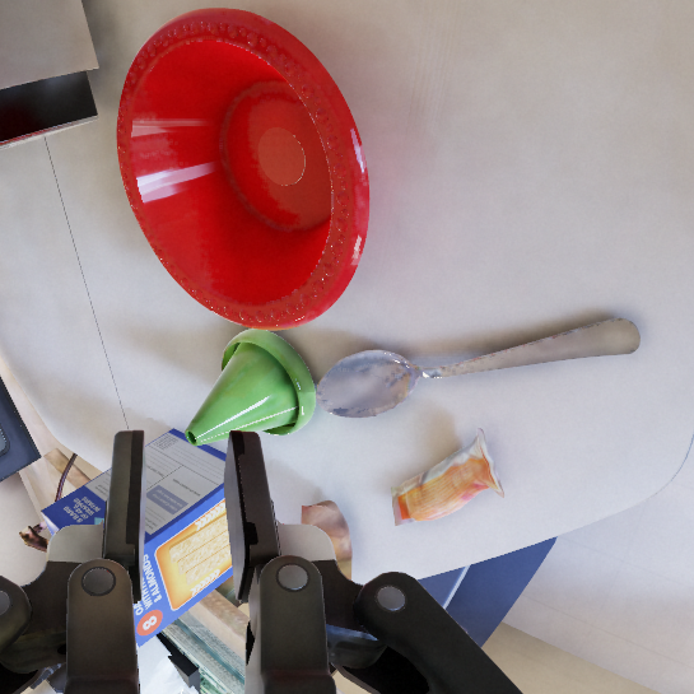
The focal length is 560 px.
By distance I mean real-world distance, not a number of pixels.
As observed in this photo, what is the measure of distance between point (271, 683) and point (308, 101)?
0.183 metres

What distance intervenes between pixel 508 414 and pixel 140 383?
0.322 metres

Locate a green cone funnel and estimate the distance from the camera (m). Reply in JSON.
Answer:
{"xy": [271, 397], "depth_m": 0.320}

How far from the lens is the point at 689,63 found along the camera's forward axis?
0.155 m

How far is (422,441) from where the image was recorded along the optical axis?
0.984ft

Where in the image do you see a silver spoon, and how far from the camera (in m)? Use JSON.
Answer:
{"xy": [375, 387], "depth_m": 0.295}

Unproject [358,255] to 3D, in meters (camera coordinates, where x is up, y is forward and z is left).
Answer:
(0.035, 0.217, -0.005)

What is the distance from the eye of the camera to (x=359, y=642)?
9.9cm

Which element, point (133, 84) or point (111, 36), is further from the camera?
point (111, 36)

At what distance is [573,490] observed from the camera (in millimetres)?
254

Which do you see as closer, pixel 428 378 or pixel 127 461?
pixel 127 461

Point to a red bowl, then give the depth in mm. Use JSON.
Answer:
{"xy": [215, 141], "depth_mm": 284}

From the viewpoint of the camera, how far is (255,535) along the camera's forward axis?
10.7cm

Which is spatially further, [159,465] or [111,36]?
[159,465]

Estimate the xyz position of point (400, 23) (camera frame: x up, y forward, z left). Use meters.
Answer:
(0.129, 0.207, -0.030)

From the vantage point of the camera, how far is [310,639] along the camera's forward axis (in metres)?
0.089

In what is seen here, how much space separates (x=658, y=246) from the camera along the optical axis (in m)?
0.191

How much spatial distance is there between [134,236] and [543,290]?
0.915ft

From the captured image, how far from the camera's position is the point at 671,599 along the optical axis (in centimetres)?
102.3

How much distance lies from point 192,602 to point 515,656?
133.6 cm

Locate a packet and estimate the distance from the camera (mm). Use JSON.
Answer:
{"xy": [441, 484], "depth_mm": 291}
